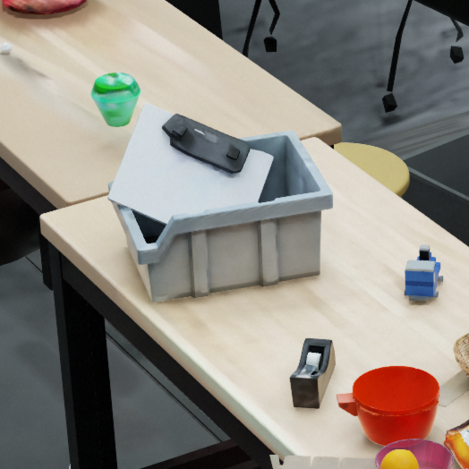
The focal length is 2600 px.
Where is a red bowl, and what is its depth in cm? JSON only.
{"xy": [400, 407], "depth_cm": 414.1}
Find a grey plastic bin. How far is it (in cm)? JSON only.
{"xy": [212, 242], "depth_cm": 448.5}
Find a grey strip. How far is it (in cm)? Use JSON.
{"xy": [360, 464], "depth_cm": 402.4}
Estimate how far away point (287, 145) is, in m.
4.69
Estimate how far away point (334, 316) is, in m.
4.44
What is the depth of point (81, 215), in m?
4.84
